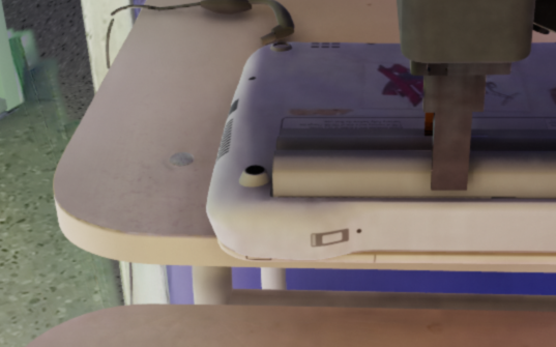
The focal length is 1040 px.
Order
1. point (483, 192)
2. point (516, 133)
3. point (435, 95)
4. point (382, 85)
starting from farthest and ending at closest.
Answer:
point (382, 85)
point (516, 133)
point (483, 192)
point (435, 95)

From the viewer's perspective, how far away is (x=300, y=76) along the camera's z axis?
57.3 cm

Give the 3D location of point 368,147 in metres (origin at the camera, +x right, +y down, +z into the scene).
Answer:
(0.041, -0.012, 0.471)

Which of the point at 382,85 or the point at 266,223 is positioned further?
the point at 382,85

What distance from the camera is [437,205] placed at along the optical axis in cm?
45.0

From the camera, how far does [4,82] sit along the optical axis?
2053 mm

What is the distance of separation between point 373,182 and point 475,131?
0.07 meters

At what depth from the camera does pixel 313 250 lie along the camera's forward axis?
1.496 feet

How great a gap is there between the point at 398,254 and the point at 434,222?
24 millimetres

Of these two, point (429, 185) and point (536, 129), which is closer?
point (429, 185)

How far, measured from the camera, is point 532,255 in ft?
1.51

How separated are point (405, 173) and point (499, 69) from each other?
0.08 meters

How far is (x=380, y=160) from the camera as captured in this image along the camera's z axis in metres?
0.45

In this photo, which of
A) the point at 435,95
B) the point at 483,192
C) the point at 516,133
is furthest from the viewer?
the point at 516,133

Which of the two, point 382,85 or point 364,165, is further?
point 382,85

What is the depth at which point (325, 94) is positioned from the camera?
548mm

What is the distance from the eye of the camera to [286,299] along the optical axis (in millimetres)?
572

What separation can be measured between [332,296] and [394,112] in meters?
0.11

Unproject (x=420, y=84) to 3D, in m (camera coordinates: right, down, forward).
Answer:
(0.077, -0.048, 0.557)

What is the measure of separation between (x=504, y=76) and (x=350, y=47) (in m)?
0.10

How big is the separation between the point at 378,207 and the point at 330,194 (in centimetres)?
2.2

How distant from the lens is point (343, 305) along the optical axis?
22.34 inches

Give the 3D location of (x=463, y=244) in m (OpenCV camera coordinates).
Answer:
(0.082, 0.032, 0.458)
